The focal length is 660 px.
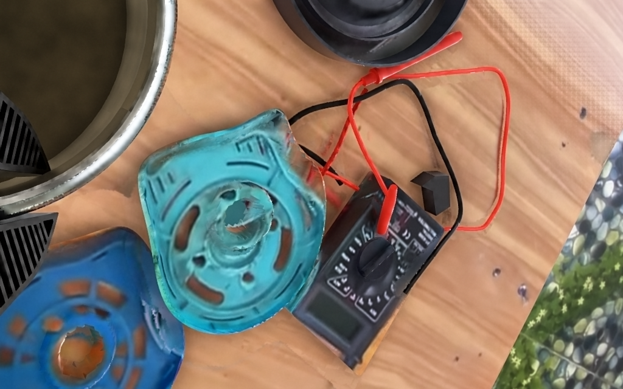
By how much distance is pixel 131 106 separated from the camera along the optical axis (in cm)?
16.1

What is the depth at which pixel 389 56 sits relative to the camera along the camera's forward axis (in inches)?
17.59

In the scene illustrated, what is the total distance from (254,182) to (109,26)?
14.0cm

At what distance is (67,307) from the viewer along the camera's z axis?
0.363 m

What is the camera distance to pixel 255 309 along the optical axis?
0.429 metres

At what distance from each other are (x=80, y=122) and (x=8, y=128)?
0.152 m

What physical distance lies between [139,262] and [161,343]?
0.054 m

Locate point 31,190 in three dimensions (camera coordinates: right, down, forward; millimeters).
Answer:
(-65, -1, 153)

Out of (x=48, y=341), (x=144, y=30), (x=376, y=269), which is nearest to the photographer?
(x=144, y=30)

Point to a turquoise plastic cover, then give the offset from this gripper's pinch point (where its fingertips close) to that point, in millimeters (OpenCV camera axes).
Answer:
[243, 254], offset (39, 38, 241)

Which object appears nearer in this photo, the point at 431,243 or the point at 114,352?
the point at 114,352

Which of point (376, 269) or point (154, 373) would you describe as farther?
point (376, 269)

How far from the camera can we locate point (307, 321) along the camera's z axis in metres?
0.448

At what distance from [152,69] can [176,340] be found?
0.926 feet

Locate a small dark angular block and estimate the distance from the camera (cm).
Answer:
[436, 194], 49.1 cm

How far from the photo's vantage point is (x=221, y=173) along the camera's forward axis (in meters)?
0.397

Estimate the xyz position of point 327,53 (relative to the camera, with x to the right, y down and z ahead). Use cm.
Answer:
(1.0, -8.8, 41.5)

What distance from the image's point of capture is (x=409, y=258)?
481mm

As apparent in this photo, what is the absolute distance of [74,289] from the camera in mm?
366
